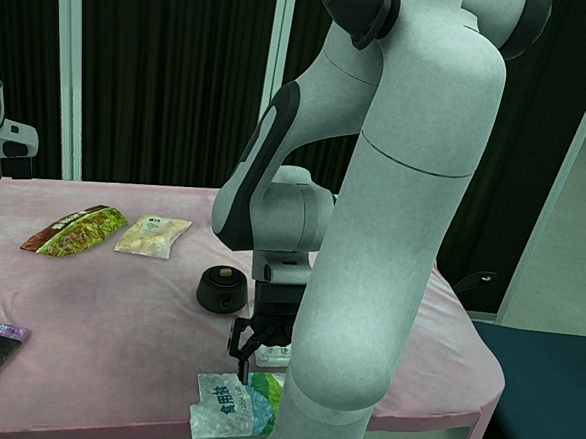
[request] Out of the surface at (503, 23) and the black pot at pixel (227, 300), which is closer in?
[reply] the surface at (503, 23)
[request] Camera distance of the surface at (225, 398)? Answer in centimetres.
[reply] 91.7 cm
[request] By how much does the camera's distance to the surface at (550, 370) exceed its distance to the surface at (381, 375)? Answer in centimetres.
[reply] 120.9 cm
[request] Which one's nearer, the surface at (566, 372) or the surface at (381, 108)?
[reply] the surface at (381, 108)
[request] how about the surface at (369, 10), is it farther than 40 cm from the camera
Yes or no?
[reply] yes
